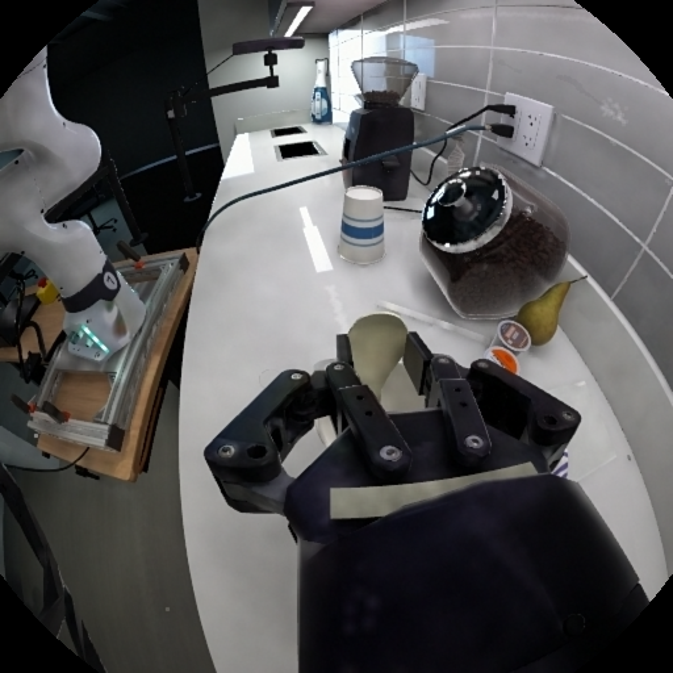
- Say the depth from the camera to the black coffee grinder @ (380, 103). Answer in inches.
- 17.1 in from the camera.
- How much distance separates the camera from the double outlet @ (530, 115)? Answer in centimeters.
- I'd estimate 28.7 cm.
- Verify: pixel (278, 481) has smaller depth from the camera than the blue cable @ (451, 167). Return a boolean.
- True
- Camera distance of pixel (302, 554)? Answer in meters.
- Looks like 0.049 m.
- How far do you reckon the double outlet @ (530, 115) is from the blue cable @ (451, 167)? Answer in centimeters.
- Somewhere around 18.4 cm.
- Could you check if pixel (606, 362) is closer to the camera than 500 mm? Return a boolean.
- True
